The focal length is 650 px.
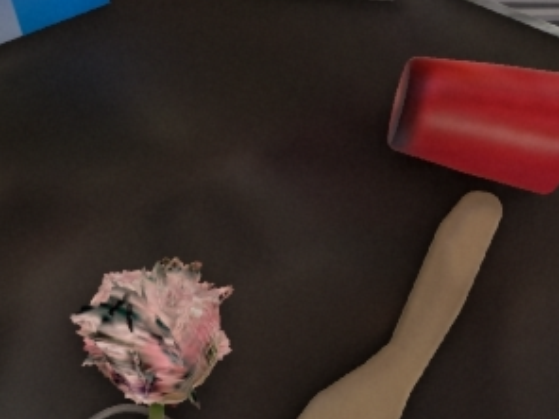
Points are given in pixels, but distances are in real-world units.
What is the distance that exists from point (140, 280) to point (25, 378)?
0.240ft

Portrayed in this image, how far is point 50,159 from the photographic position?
364 mm

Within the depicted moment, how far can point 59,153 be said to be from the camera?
36.8cm

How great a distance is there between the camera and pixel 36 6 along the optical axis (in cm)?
40.6

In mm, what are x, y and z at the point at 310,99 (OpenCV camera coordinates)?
(20, -73, 431)

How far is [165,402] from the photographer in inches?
11.17

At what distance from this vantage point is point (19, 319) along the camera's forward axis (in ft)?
1.027

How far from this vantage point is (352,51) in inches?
18.27

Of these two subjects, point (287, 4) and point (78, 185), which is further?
point (287, 4)

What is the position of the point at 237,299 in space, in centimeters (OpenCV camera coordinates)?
(-2.2, 4.7, 34.2)

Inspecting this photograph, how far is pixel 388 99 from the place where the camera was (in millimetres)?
446

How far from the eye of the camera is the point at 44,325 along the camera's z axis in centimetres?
31.4

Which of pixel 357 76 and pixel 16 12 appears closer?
pixel 16 12

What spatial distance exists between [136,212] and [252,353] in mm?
100

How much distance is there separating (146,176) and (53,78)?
0.297ft

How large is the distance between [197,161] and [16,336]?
0.456 ft

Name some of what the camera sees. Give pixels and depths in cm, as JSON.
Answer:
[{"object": "pink artificial flower", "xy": [163, 312], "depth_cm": 27.5}, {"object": "red cup", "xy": [482, 140], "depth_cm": 37.4}]

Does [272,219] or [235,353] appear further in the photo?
[272,219]
